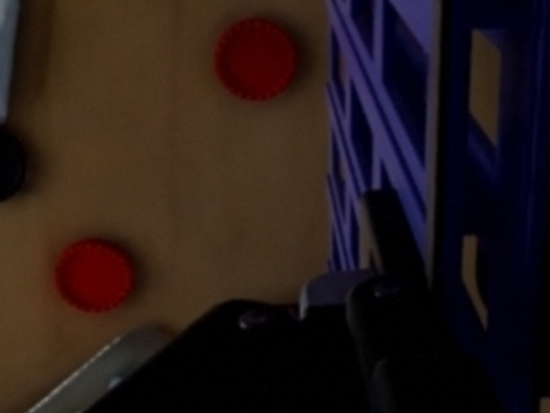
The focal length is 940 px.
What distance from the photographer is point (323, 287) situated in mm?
141

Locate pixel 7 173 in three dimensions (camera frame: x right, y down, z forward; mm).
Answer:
(-107, -14, 383)

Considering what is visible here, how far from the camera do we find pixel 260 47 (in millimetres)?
365

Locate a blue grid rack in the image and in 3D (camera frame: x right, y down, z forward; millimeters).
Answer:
[441,169], at (23, -5, 126)

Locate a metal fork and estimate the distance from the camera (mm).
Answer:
(65, 399), 423 mm

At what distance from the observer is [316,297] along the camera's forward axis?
0.455ft

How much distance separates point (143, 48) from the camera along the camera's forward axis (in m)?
0.37

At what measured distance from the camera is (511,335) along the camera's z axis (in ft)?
0.46

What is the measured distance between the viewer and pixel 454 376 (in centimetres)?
10.2

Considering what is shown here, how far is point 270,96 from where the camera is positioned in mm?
371

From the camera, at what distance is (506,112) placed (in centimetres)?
13.5
